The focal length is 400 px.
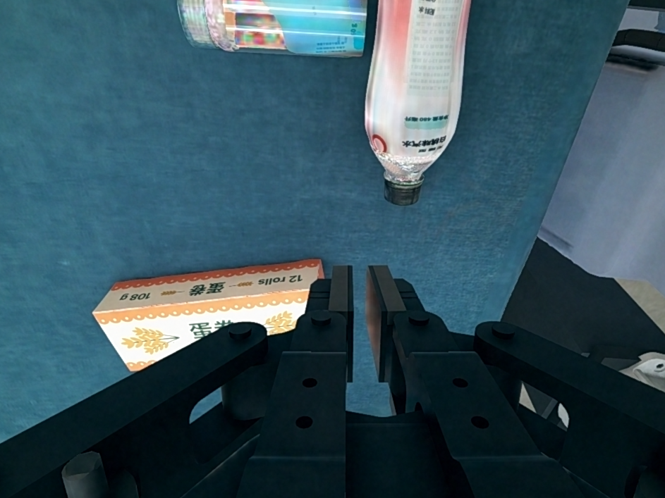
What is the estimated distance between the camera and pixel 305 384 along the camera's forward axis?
68 mm

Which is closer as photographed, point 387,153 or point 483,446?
point 483,446

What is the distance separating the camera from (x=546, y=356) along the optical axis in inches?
3.23

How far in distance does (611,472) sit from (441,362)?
0.035m

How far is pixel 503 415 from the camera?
59 mm

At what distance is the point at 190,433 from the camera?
0.250ft

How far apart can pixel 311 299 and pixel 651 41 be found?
0.534 meters

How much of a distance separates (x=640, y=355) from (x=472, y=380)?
546mm

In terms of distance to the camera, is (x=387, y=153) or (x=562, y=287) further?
(x=562, y=287)

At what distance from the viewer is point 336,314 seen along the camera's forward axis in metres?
0.100

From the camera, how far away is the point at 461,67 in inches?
10.37

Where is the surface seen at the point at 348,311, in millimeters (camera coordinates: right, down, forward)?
(4, 16, 104)

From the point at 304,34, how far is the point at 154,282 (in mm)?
292

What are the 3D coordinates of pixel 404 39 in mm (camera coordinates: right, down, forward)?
(44, -130, 246)

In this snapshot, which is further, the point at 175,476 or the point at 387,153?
the point at 387,153

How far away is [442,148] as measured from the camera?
11.44 inches

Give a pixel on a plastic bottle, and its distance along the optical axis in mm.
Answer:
[433, 63], 249 mm

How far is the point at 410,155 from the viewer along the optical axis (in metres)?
0.284
